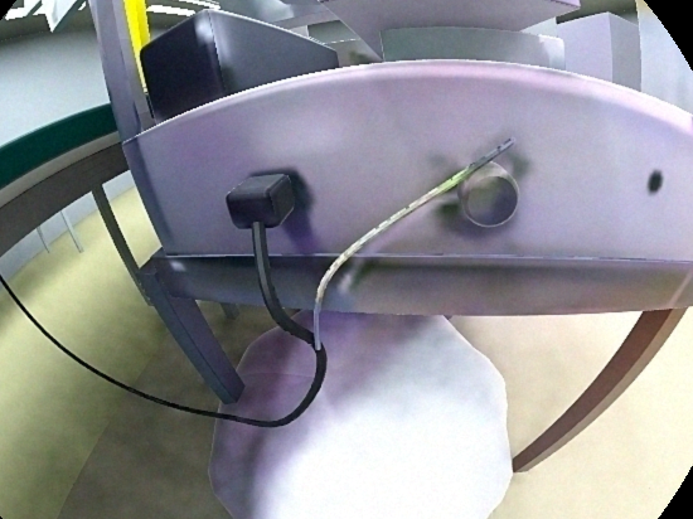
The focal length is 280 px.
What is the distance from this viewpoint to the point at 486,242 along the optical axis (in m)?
0.167

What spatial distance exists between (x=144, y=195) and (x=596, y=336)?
1.252 metres

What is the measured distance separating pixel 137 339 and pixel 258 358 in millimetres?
838

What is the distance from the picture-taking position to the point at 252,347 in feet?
1.837

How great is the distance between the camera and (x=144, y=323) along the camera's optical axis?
1.015 metres

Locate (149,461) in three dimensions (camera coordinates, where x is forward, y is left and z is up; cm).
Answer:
(51.8, 55.1, -57.2)

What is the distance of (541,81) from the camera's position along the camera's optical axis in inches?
4.14

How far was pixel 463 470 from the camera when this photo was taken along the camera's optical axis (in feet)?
1.040

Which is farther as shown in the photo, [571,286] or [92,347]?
[92,347]

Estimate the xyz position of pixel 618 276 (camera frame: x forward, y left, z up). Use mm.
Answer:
(149, -211, -11)

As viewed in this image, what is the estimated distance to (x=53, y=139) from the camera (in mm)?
122

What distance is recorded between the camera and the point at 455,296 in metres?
0.194

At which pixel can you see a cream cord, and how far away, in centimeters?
[362,239], 14.3 centimeters

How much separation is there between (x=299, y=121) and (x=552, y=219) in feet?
0.544

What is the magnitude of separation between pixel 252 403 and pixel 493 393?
17.34 inches

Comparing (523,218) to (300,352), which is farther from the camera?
(300,352)

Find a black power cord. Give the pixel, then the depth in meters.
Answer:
[266,270], 0.150 meters

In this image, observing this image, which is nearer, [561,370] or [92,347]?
[561,370]

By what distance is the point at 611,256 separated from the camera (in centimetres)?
14.5
